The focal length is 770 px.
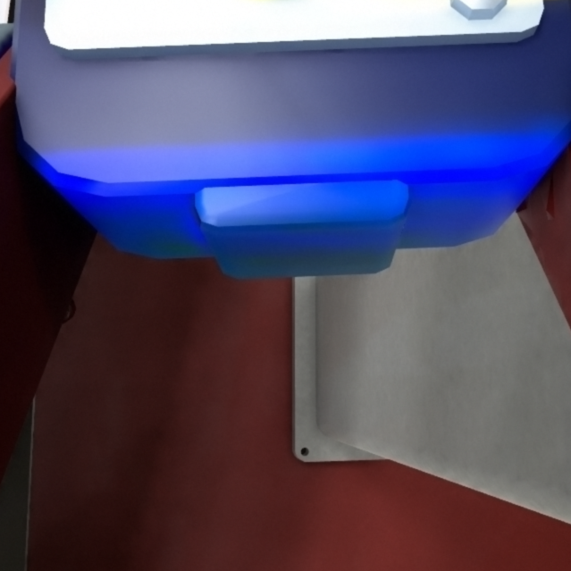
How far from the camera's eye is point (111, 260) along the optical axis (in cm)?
61.9

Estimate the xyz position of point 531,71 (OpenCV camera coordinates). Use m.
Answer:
(0.019, -0.017, 0.059)

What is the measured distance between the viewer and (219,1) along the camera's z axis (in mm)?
60

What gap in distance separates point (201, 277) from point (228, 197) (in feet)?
1.887

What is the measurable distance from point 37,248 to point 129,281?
1.854 ft

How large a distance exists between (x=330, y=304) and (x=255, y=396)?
10.6 centimetres

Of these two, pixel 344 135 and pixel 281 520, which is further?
pixel 281 520

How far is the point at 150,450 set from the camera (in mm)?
608

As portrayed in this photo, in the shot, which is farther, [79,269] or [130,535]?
[130,535]

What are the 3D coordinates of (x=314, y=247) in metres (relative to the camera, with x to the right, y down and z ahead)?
(0.002, -0.003, 0.063)

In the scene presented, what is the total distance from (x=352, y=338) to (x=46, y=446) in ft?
0.836

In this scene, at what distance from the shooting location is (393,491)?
638mm

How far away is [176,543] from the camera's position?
604mm

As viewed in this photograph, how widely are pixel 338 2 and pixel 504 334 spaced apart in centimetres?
25.1

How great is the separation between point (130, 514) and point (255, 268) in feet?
1.875

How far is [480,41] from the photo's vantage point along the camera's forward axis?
5.9 centimetres

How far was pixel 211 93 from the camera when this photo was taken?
0.196ft

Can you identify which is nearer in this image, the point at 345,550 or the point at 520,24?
the point at 520,24

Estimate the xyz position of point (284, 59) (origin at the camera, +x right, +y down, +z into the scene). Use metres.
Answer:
(0.000, -0.018, 0.060)

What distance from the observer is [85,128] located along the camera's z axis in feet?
0.195

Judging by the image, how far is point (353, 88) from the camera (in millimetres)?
59
